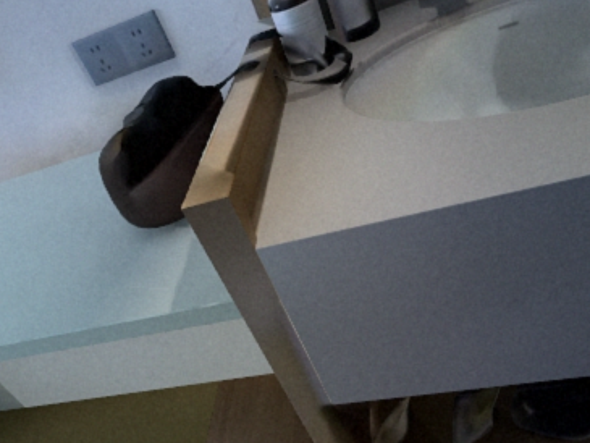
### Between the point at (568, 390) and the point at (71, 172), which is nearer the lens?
The point at (568, 390)

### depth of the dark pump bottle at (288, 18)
687 millimeters

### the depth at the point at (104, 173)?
710 millimeters

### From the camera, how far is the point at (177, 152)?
656 millimeters

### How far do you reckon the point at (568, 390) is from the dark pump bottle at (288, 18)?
561 millimeters

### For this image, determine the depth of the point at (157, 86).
683 millimeters

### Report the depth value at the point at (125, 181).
687 millimeters

